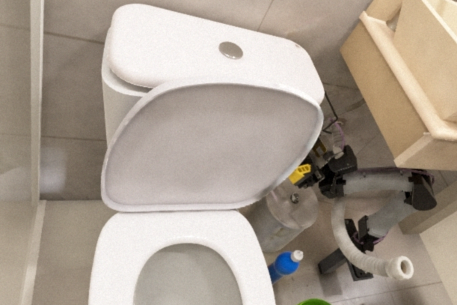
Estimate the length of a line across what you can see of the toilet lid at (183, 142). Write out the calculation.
Actual size ≈ 38.2 cm
Edge pixels: (109, 145), (316, 139)
Size in pixels = √((316 − 109)² + (145 − 139)²) = 207 px
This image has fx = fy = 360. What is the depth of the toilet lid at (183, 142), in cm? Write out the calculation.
Depth = focal length × actual size / size in pixels = 360 × 38.2 / 207 = 66.4 cm
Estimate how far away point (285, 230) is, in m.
1.20
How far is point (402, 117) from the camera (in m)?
0.71
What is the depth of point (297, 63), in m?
0.75
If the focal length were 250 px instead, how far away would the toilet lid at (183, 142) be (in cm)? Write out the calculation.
Depth = focal length × actual size / size in pixels = 250 × 38.2 / 207 = 46.1 cm
